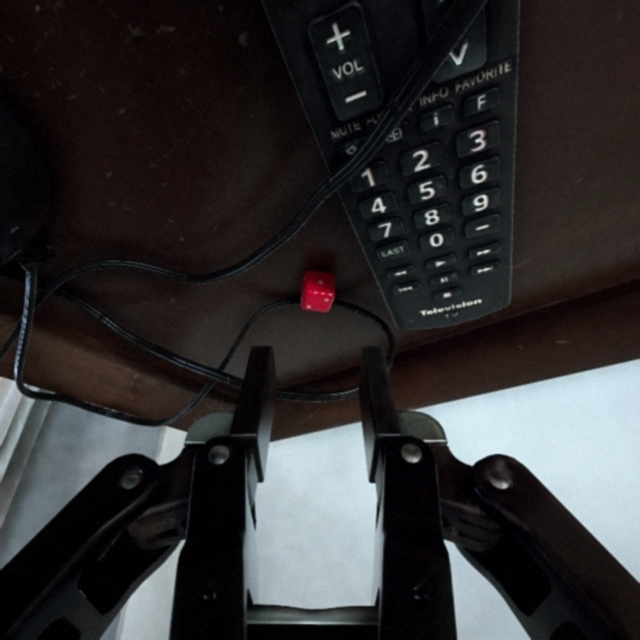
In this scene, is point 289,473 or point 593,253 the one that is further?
point 289,473

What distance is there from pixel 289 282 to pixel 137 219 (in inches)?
2.83

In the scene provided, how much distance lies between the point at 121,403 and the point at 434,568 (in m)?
0.247

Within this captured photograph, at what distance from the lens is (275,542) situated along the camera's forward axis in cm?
32.2

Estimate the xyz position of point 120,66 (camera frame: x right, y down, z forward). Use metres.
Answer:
(-0.057, -0.072, 0.110)

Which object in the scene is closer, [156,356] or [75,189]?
[75,189]

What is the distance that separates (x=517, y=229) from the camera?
162mm

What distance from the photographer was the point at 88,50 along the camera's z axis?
107mm

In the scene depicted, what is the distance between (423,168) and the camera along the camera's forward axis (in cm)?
10.7

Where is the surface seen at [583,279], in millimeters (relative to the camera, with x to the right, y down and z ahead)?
(129, -20, 190)

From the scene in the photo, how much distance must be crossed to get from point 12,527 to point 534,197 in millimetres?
1378

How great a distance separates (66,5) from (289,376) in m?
0.225

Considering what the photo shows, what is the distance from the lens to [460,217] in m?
0.123

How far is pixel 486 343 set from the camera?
0.221 metres

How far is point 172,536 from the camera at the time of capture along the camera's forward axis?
92 millimetres

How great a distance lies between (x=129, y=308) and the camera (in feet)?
0.689

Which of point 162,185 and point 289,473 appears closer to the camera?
point 162,185
